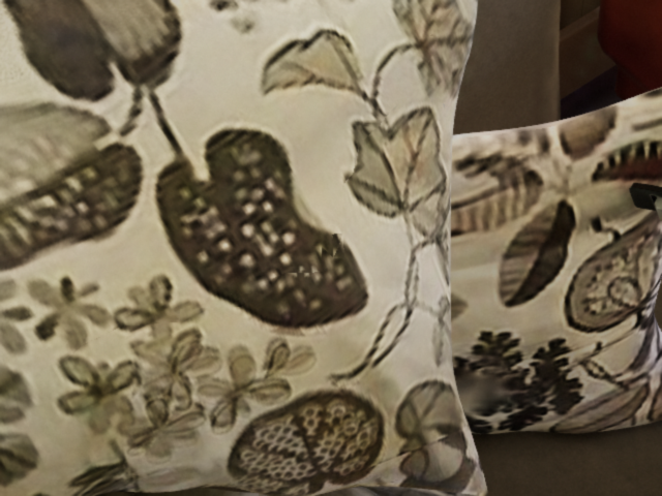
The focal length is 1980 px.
How far from the camera would you say the surface at (505, 53) is, in m? Reply in plain English. Answer: Approximately 1.84 meters.
Taking depth into account, what's the distance between the surface at (336, 460) and the surface at (505, 53), in m? Reply in plain English. Answer: It's about 0.57 meters.
If I'm looking through this camera, how far away is the surface at (287, 351), in m? Reply in plain English. Answer: Depth: 1.36 meters.
I want to know how far the surface at (426, 357) is from the surface at (287, 351). Report lengths in m. Reply in plain English. Answer: I get 0.12 meters.
How far is the surface at (44, 335) from me, looking through this camera, in m? Reply in plain English. Answer: About 1.33 meters from the camera.
Determine whether the surface at (397, 417) is located at a distance greater than 1 meter from the camera. Answer yes or no. Answer: yes
